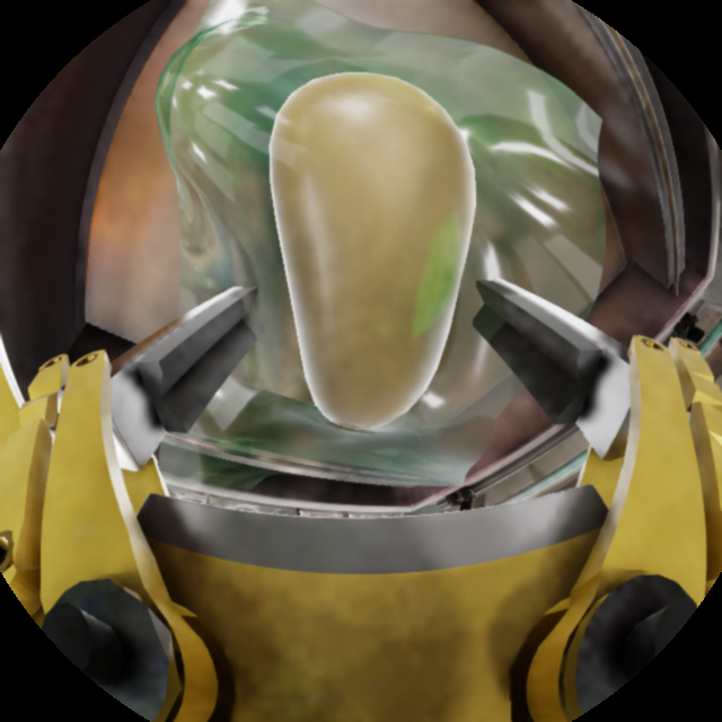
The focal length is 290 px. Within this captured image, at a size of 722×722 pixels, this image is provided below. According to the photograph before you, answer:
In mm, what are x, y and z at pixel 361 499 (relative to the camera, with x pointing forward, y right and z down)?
(279, 1, 145)

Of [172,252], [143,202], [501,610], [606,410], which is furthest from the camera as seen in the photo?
[172,252]

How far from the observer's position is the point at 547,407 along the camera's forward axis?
61mm

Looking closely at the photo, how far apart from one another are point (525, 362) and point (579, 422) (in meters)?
0.025

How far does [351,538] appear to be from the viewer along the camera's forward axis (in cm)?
1.9

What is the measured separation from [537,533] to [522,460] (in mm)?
329

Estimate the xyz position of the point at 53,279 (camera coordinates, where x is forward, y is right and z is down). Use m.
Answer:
(0.101, -0.195, -0.052)

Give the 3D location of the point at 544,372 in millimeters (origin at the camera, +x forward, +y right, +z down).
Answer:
(67, 49, 3)

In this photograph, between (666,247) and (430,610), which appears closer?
(430,610)

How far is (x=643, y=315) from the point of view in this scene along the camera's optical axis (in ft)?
0.543

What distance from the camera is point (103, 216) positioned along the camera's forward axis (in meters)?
0.100

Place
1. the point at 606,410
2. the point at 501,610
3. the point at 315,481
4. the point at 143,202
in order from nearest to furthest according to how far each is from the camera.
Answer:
the point at 501,610
the point at 606,410
the point at 143,202
the point at 315,481

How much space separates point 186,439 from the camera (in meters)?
0.158

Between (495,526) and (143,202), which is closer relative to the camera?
(495,526)

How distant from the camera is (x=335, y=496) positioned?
0.262 m

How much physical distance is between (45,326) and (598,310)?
1.478 ft

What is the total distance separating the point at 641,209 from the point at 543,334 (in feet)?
0.590

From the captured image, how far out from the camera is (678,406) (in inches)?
0.81

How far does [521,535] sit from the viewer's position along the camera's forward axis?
18mm

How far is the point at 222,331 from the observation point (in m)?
0.088

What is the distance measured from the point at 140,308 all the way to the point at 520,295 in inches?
8.21

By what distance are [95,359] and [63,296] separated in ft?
0.597

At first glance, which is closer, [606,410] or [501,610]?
[501,610]
